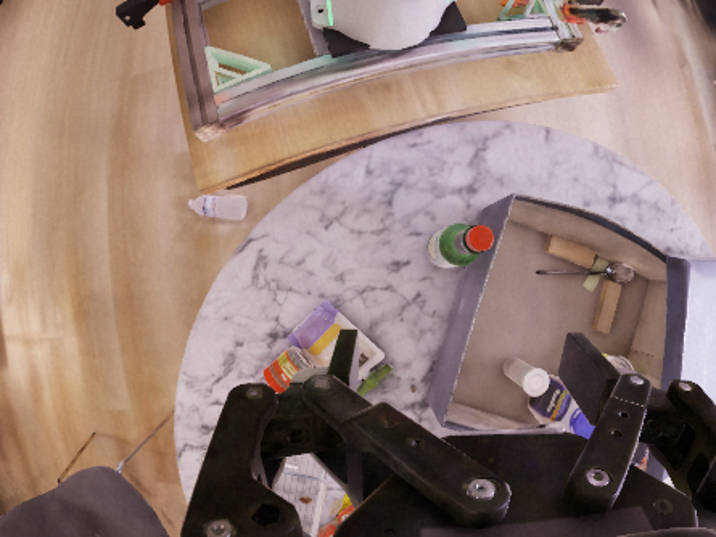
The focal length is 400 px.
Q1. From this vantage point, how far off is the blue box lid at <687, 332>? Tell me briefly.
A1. The depth is 0.37 meters.

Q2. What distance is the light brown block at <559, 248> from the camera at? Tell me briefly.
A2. I'd say 0.50 meters.

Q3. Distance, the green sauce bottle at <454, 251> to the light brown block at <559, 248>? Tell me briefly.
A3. My estimate is 0.20 meters.

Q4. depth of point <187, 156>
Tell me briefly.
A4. 1.29 meters or so.

